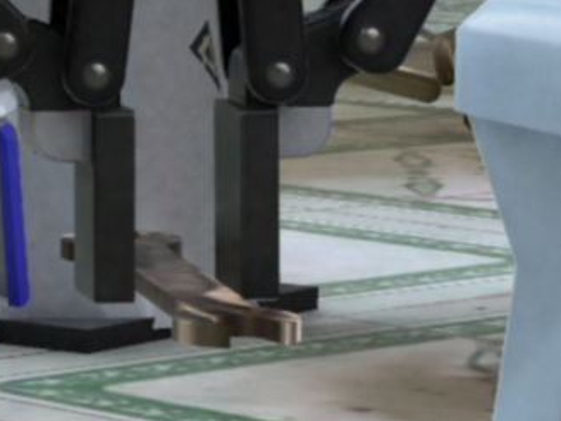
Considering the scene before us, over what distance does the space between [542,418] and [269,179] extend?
22.4cm

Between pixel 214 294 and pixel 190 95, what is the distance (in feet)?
2.84

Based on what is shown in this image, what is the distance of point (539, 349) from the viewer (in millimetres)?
960

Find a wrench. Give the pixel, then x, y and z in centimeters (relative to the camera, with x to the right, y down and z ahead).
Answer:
(222, 315), at (-1.1, 1.9, 70.8)

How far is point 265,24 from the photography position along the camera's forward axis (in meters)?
0.74

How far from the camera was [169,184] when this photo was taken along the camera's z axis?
5.214 ft

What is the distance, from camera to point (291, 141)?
2.470 feet

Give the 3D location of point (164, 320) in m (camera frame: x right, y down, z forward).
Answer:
(-0.048, 0.045, 1.582)

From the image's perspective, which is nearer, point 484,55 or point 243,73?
point 243,73

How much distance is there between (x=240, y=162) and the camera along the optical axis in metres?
0.75

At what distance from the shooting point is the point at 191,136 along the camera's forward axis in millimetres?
1597

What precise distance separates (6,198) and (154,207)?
0.06 meters

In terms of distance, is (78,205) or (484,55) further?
(484,55)

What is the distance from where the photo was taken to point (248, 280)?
750 millimetres

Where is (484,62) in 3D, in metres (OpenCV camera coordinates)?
(0.050, -0.036, 0.941)

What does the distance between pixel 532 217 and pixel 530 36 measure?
0.192ft

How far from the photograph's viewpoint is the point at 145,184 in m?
1.58
